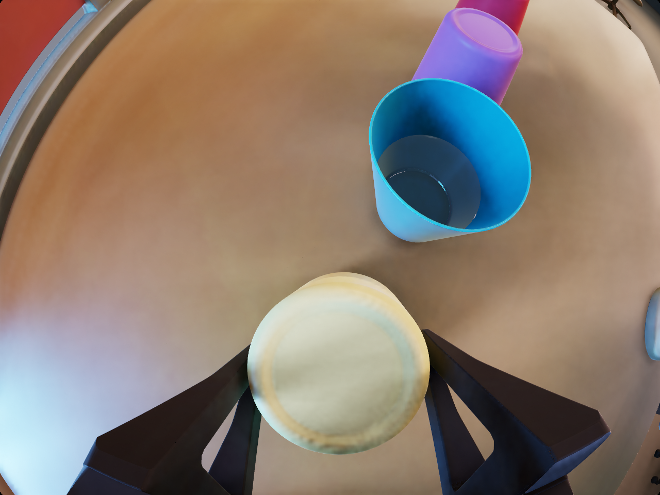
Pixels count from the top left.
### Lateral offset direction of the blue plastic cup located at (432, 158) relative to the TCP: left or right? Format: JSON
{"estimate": "right"}

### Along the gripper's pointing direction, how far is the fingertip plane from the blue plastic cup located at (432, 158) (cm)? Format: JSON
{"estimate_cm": 8.0}

